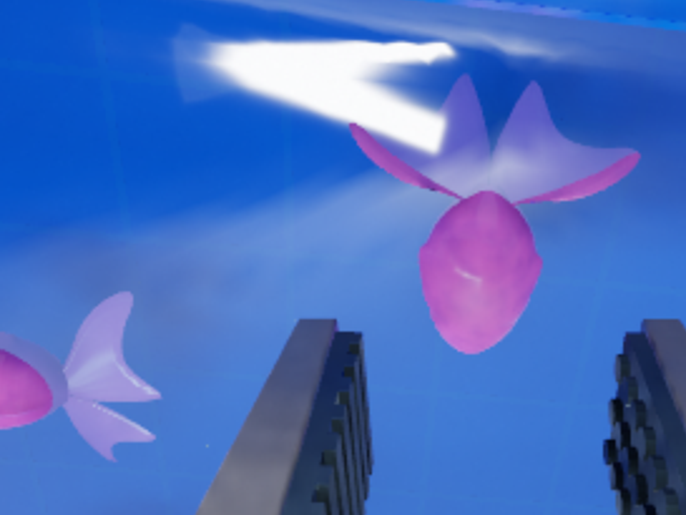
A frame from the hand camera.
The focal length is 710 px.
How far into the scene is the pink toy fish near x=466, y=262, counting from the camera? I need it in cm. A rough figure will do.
Around 9 centimetres
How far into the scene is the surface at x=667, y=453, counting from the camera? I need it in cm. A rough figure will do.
Around 6 centimetres
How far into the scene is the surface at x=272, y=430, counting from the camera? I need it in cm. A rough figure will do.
Around 6 centimetres
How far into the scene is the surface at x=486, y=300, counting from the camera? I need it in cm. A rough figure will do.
Around 10 centimetres
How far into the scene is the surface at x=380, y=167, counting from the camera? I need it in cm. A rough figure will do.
Around 10 centimetres
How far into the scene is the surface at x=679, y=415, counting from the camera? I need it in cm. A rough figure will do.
Around 6 centimetres
